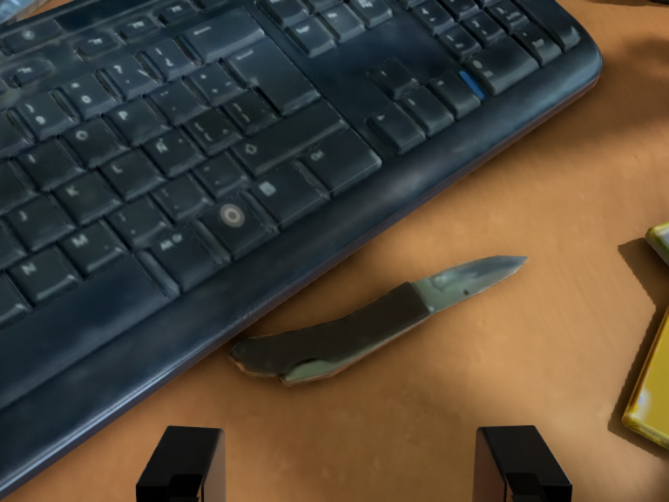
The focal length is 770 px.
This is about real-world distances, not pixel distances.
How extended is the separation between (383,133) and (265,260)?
0.081 m

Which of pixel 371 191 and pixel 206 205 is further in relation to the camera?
pixel 371 191

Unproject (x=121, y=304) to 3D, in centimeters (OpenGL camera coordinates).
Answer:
(-7.2, -1.8, -26.2)

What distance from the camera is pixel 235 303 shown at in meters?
0.278

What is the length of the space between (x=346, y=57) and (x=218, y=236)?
0.112 m

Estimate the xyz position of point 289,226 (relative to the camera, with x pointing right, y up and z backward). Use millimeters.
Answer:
(-17, 10, -296)

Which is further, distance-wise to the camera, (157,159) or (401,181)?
(401,181)

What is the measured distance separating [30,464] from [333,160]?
15.8cm

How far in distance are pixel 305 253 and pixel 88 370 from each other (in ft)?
0.296

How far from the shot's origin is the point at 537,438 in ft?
0.351

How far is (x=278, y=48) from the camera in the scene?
1.096 ft

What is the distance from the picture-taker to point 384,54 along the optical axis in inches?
13.83

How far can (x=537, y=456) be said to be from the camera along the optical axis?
0.335 feet

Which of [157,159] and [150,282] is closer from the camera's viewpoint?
[150,282]

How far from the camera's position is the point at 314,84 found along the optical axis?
1.090ft

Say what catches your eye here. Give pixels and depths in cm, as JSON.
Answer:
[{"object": "folding knife", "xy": [311, 346], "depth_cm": 28.2}]

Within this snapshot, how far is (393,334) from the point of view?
0.290 metres

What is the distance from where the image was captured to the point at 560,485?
0.314 feet
